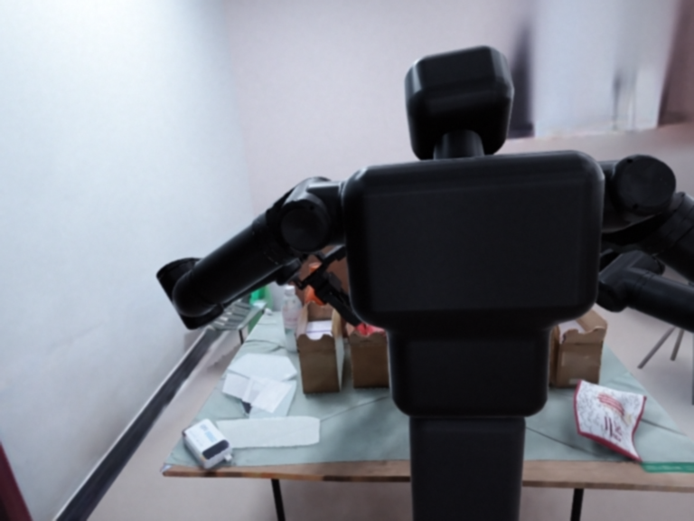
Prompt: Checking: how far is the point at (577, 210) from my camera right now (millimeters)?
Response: 504

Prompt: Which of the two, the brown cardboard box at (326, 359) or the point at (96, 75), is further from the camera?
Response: point at (96, 75)

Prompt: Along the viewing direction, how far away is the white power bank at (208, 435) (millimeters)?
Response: 1026

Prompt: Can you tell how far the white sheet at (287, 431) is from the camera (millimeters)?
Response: 1050

